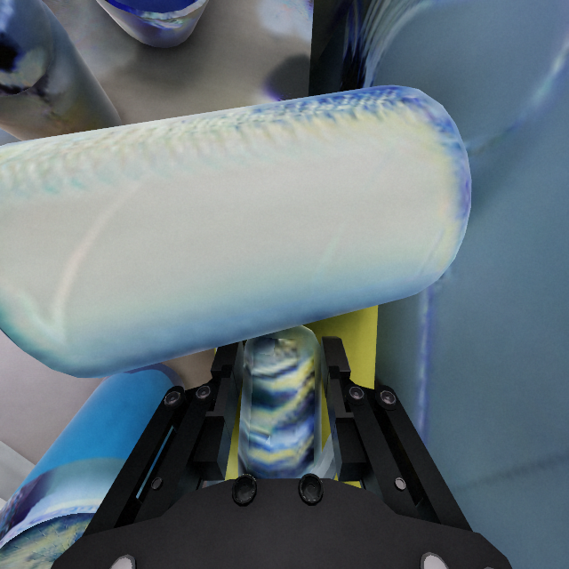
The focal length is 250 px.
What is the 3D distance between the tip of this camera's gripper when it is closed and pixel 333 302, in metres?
0.053

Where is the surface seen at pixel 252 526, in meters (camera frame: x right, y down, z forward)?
(-0.007, 0.052, 0.053)

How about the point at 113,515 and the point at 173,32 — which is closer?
the point at 113,515

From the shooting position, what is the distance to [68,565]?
4.9cm

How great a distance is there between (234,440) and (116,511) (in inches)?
3.37

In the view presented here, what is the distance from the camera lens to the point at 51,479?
9.7 cm

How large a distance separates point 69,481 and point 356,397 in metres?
0.116

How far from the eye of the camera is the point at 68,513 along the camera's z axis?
8.9cm

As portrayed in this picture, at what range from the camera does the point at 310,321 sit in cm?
7.5

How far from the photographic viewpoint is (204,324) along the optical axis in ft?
0.194

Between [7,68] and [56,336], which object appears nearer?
[56,336]

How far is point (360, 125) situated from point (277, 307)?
45 millimetres

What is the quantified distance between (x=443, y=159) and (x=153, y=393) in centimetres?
18.7

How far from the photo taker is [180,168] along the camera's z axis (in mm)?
50

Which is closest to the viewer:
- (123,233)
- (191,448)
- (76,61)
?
(123,233)

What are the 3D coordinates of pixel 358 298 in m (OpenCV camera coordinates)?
(0.020, 0.004, 0.067)

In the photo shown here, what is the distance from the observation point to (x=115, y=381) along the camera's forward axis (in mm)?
166

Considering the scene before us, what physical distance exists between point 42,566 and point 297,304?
0.140 m

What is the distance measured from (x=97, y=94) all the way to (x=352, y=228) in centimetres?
16.6

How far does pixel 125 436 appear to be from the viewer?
120 millimetres

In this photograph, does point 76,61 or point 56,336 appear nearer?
point 56,336

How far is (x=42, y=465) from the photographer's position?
10.6 centimetres

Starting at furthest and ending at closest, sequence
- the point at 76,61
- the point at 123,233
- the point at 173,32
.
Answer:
1. the point at 173,32
2. the point at 76,61
3. the point at 123,233

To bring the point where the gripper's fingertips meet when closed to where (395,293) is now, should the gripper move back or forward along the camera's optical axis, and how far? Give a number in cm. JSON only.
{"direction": "back", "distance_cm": 4.1}

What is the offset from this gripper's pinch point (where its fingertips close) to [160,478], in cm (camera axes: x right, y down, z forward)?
(-3.0, 2.0, -4.9)

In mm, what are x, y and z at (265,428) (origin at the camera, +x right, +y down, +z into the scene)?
(-7, 54, 93)

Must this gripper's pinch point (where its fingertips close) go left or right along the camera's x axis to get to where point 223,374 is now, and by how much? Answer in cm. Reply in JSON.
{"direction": "left", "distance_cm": 2.1}
